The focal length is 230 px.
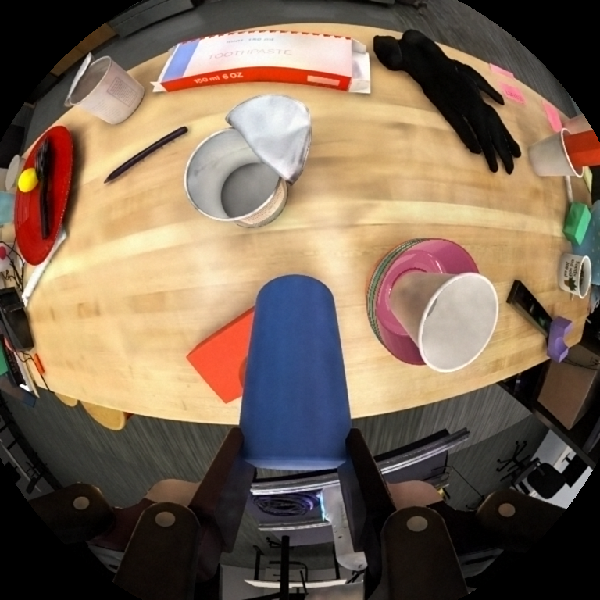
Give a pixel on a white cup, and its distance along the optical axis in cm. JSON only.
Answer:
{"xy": [444, 324], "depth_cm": 20.1}

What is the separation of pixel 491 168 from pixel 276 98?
0.299m

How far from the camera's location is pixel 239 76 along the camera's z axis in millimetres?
179

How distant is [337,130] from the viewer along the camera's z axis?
0.698ft

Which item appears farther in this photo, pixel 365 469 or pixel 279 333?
pixel 279 333

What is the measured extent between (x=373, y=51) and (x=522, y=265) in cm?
38.5

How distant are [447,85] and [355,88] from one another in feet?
0.446

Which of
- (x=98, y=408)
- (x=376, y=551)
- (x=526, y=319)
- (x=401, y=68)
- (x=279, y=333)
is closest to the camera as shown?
(x=376, y=551)

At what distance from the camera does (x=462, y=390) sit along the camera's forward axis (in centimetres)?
29.6

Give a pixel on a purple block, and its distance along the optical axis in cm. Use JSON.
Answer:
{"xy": [560, 327], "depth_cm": 22.9}

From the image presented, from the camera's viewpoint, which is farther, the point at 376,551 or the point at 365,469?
the point at 365,469

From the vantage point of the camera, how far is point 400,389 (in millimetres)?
291

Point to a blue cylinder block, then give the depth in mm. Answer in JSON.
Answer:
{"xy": [294, 387], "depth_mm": 66}

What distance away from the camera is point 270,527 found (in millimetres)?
495

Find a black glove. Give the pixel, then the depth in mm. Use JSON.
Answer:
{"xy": [448, 96], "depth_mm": 179}

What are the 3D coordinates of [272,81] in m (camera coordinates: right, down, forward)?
(-0.033, -0.263, 0.193)

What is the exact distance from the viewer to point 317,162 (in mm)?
223

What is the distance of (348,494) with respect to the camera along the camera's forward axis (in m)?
0.048

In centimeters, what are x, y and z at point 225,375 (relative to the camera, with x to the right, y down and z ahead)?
(-8.3, 8.4, 24.2)

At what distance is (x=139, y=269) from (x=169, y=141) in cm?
16.6

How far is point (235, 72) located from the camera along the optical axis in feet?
0.560
